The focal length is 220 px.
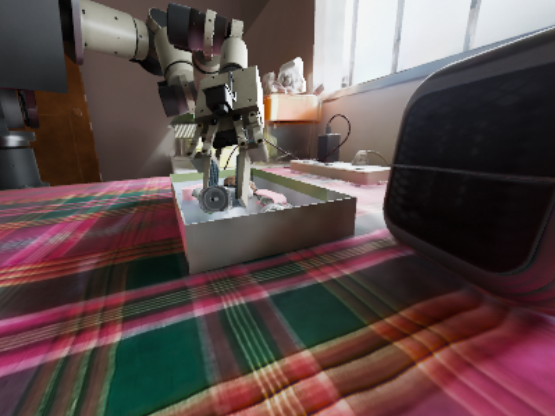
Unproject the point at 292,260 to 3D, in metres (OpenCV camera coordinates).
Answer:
(0.008, 0.039, 0.177)

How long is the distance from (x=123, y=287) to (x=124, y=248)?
6.3 cm

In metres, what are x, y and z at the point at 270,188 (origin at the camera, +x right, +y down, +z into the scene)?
(-0.019, -0.035, 0.360)

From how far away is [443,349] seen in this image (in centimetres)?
11.1

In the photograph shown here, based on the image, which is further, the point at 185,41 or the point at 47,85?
the point at 47,85

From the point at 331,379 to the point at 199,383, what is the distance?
0.169ft

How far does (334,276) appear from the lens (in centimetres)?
16.0

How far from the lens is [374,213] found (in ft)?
0.92

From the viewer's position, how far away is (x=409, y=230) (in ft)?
0.61

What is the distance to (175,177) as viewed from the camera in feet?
1.15

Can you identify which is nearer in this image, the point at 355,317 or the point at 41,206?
the point at 355,317

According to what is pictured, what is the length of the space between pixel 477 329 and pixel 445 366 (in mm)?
33

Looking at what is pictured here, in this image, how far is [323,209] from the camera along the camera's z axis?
7.69 inches

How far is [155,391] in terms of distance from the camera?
0.275 feet

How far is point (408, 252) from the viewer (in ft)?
0.63

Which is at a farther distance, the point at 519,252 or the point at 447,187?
the point at 447,187

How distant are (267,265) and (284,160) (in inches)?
25.69
